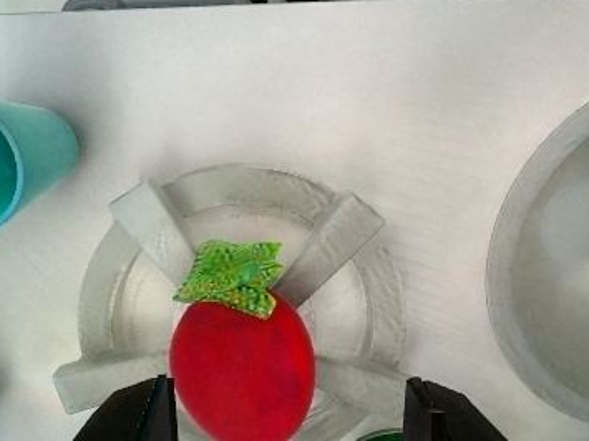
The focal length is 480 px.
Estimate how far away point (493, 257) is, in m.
0.200
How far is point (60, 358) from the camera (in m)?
0.201
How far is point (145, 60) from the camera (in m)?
0.177
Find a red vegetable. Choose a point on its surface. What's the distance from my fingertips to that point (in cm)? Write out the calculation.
Where the fingertips would meet: pixel (290, 415), depth ~ 11.3 cm
Red vegetable: pixel (224, 325), depth ~ 14.5 cm
Ahead = object depth - fingertip depth = 14.5 - 11.3 = 3.2 cm
Right of the fingertips ~ -1.9 cm
Down from the fingertips ~ -1.3 cm
Straight-line distance = sqrt(ahead**2 + right**2 + down**2) = sqrt(3.2**2 + (-1.9)**2 + (-1.3)**2) = 3.9 cm
